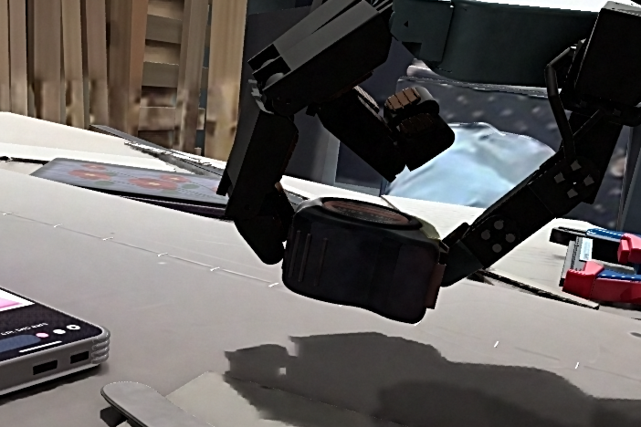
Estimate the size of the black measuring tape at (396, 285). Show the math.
Real span ≈ 6.6 cm
Opposite edges: (287, 236), (442, 277)
Span in the image = √((442 - 287)² + (277 - 236)²) = 160 px
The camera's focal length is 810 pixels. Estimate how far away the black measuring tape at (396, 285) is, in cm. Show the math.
Distance from the camera = focal length × real span / span in the image = 810 × 6.6 / 160 = 33.4 cm
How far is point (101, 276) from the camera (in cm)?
45.2
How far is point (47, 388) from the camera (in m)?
0.305
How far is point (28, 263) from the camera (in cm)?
45.7
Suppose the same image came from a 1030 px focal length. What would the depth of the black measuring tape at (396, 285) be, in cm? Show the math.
Distance from the camera = focal length × real span / span in the image = 1030 × 6.6 / 160 = 42.5 cm
